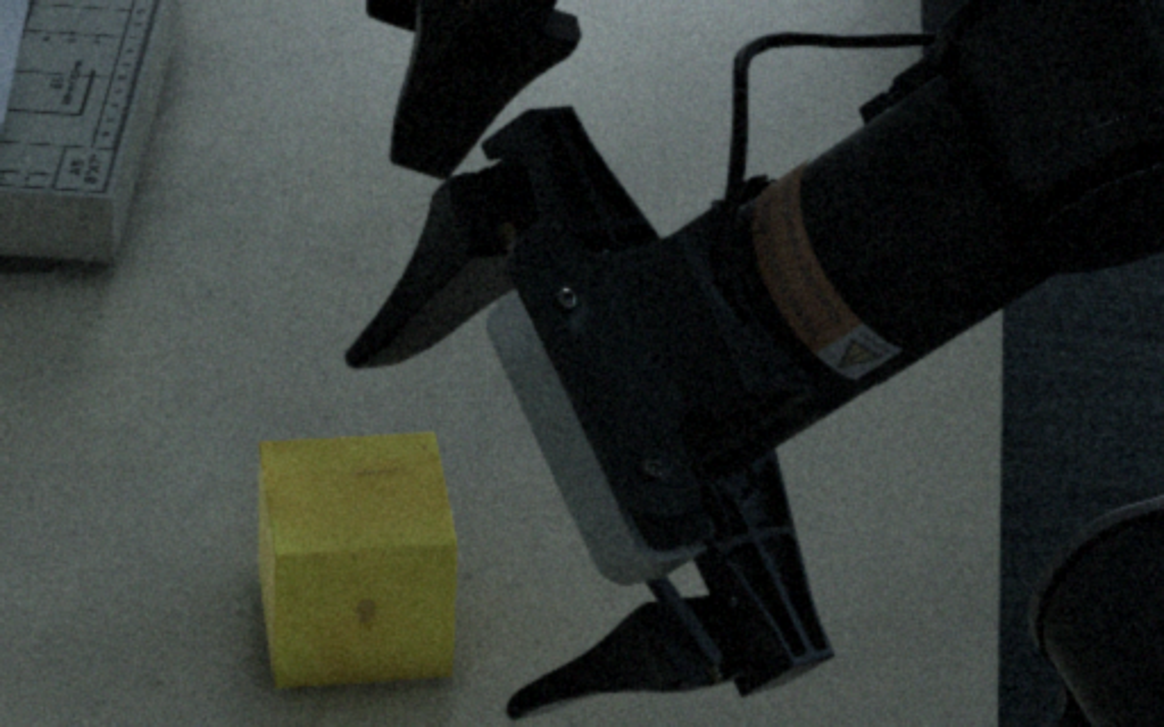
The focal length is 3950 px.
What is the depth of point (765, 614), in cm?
101.1
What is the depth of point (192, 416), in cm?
143.7
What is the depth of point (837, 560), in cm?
139.1
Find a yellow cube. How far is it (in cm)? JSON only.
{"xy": [364, 609], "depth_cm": 130.5}
